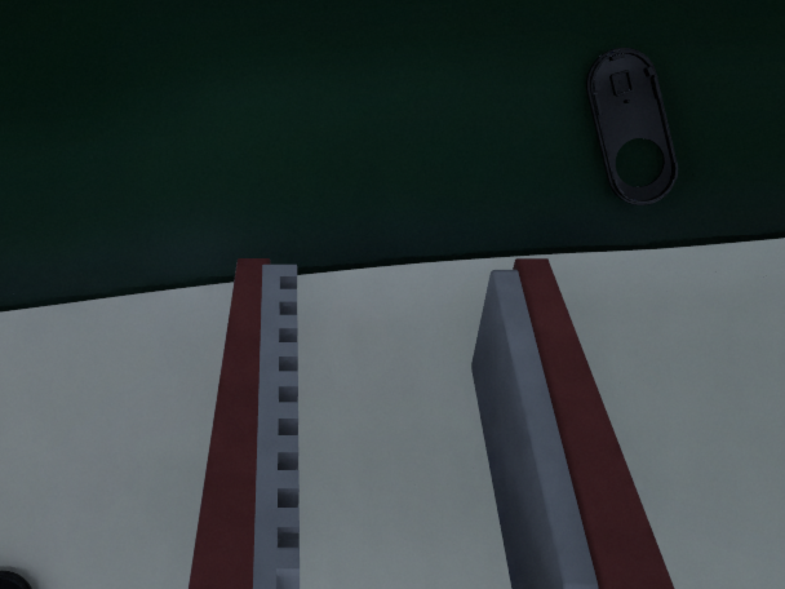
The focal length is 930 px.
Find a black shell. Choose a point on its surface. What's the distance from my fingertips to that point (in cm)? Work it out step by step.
Where the fingertips would meet: at (387, 318), depth ~ 11.6 cm
Black shell: at (621, 100), depth ~ 19.1 cm
Ahead = object depth - fingertip depth = 19.1 - 11.6 = 7.5 cm
Right of the fingertips ~ 5.6 cm
Down from the fingertips ~ -4.0 cm
Distance = sqrt(ahead**2 + right**2 + down**2) = sqrt(7.5**2 + 5.6**2 + (-4.0)**2) = 10.2 cm
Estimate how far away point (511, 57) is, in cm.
19.2
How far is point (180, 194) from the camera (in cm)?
19.6
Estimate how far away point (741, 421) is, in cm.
19.6
